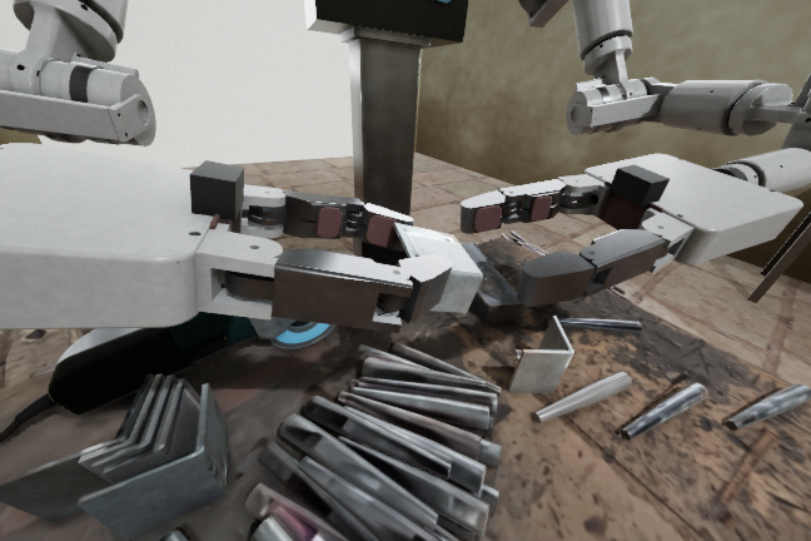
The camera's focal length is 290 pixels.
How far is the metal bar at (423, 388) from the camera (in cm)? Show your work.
Actual size ~ 15.6 cm
Edge pixels: (361, 376), (496, 404)
Size in pixels = sqrt((496 - 361)**2 + (404 - 376)**2) = 138 px
Distance from the camera = focal length * actual size / size in pixels = 290 * 15.6 / 138 = 32.8 cm
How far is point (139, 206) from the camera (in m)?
0.164
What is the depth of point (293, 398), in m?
0.346
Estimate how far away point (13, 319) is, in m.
0.121
